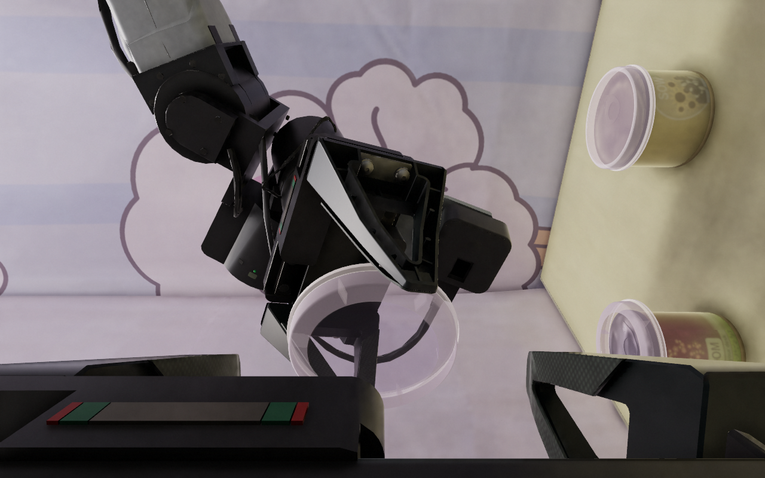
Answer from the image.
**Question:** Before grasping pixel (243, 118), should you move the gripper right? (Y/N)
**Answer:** N

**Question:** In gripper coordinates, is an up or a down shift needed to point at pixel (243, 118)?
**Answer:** up

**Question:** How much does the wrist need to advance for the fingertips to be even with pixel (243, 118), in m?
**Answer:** 0.132

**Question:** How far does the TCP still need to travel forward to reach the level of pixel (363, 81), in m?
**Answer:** 0.403

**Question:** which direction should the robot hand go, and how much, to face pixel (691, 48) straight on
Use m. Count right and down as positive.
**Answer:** +0.242, -0.169

